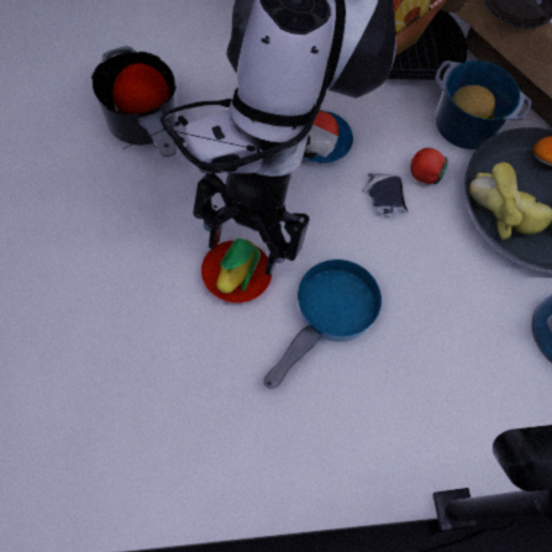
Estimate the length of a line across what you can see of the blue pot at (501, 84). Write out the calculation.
Actual size ≈ 13.6 cm
Edges: (438, 104), (531, 104)
Size in the image = 531 - 438 = 93 px
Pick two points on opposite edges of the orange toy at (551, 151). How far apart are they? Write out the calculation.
Actual size ≈ 4.7 cm
Edges: (551, 135), (551, 166)
Size in the image = 166 - 135 = 31 px
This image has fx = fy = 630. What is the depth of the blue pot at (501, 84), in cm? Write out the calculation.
Distance = focal length · actual size / size in the image = 630 · 13.6 / 93 = 92.1 cm
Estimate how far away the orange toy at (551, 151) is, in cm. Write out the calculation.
Distance = focal length · actual size / size in the image = 630 · 4.7 / 31 = 95.5 cm
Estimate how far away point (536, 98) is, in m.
1.03
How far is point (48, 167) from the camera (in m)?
0.92
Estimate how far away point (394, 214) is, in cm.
93.9
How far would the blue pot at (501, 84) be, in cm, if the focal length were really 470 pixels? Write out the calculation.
Distance = focal length · actual size / size in the image = 470 · 13.6 / 93 = 68.7 cm
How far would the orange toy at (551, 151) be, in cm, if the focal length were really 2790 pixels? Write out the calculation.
Distance = focal length · actual size / size in the image = 2790 · 4.7 / 31 = 423.0 cm
